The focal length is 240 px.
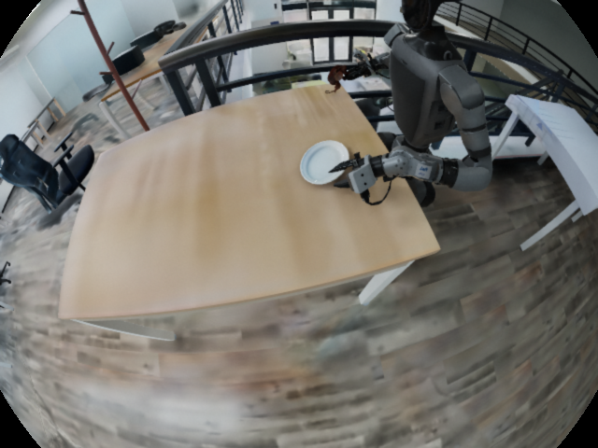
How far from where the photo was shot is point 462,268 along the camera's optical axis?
1184 mm

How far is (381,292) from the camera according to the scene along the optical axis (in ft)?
3.88

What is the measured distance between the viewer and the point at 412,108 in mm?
473

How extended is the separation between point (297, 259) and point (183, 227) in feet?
1.06

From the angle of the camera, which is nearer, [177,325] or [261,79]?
[261,79]

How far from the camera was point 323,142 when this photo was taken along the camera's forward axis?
0.67 metres

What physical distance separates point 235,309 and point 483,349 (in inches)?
57.51

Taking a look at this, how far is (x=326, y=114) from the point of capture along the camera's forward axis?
0.77 metres

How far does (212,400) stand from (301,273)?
1.06 metres

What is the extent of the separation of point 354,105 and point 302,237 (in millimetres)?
570

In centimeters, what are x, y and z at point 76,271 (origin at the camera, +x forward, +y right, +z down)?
(54.1, -76.6, 16.2)

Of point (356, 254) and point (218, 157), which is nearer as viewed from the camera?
point (356, 254)

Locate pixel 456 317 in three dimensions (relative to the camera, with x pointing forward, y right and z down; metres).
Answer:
(1.052, 0.890, 0.531)

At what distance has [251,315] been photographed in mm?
1183

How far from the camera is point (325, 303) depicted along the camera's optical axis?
3.885 feet

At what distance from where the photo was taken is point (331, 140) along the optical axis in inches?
26.46

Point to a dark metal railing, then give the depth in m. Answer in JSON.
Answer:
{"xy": [213, 45], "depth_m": 0.711}
